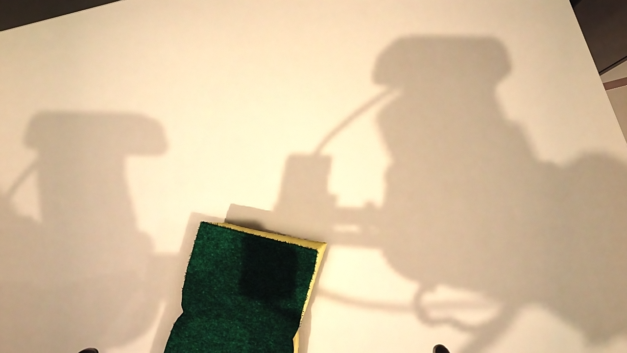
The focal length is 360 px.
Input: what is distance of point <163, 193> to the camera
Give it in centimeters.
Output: 23.4cm
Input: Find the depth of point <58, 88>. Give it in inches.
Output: 9.8in
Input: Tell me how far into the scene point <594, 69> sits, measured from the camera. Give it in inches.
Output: 9.2in
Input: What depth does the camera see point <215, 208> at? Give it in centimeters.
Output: 23.1cm
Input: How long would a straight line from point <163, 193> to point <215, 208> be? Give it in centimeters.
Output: 3.6cm
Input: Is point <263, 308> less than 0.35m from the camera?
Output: yes
